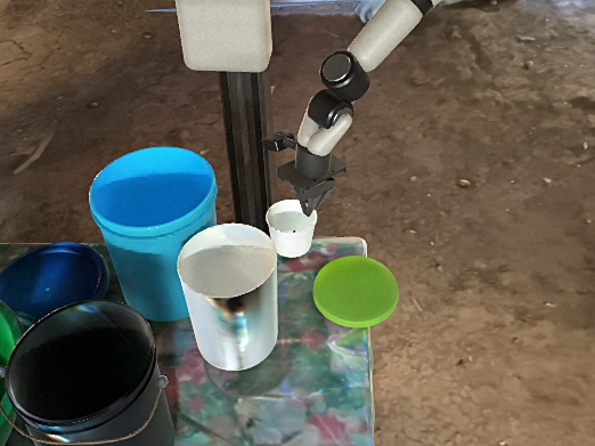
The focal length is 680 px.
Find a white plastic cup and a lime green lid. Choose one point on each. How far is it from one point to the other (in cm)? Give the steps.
White plastic cup: pixel (280, 220), depth ≈ 117.1 cm
Lime green lid: pixel (356, 280), depth ≈ 109.1 cm
Difference across the image ≈ 15.1 cm
Depth difference = 117.1 - 109.1 = 8.0 cm
Distance = √(difference across the image² + depth difference²) = √(15.1² + 8.0²) = 17.1 cm
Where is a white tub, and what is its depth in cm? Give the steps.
Pixel: (242, 308)
Edge pixels: (226, 223), (228, 370)
Size in pixels = √((228 - 226)² + (370 - 223)²) = 147 px
Real size ≈ 20.7 cm
Distance from the camera = focal length × real size / size in pixels = 680 × 20.7 / 147 = 95.8 cm
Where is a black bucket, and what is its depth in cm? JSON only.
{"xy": [82, 419], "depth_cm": 70.7}
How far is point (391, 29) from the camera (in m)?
1.020
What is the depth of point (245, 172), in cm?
164.7
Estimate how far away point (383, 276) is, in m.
1.096
